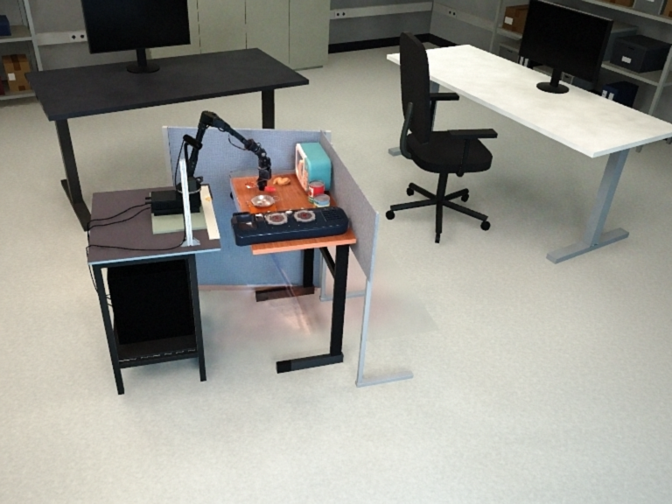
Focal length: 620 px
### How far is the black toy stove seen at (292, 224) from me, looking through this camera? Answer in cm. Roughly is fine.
237 centimeters

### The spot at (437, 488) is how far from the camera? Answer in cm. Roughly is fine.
226 centimeters

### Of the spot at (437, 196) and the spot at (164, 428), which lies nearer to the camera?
the spot at (164, 428)

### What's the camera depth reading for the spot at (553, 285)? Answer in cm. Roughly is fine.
337 centimeters

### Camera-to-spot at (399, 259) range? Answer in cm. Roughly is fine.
351 centimeters

